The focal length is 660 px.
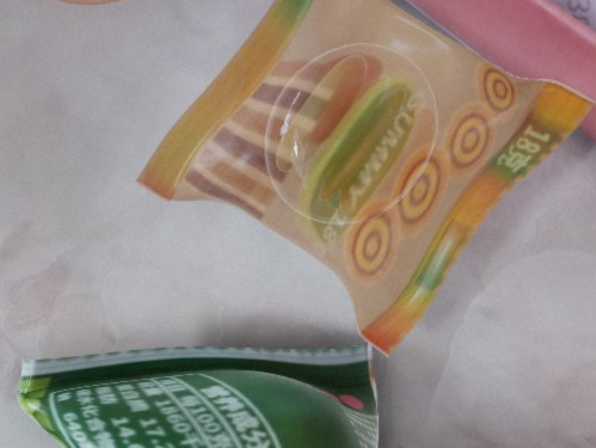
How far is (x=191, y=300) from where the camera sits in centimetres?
12.1

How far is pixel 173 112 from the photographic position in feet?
0.399

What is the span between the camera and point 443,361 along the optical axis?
12.3 cm

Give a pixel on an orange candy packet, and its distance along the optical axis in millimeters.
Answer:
[381, 175], 100 millimeters

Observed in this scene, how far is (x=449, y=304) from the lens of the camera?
123mm

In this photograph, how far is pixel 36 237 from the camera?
0.392 ft

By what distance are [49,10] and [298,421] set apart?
8.6 centimetres

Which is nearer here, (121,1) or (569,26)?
(569,26)

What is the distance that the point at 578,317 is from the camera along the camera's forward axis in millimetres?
124

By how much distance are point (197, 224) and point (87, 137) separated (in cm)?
2.6

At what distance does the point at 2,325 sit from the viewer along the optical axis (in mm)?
118

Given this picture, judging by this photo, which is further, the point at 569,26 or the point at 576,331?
the point at 576,331

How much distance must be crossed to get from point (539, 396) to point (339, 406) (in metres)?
0.045

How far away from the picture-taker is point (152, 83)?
122 mm

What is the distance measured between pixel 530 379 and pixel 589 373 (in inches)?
0.43

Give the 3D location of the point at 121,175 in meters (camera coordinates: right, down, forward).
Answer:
(-0.033, -0.009, 0.121)

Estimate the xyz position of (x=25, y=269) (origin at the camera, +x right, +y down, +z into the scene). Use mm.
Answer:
(-50, 8, 119)

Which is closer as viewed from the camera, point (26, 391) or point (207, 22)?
point (26, 391)
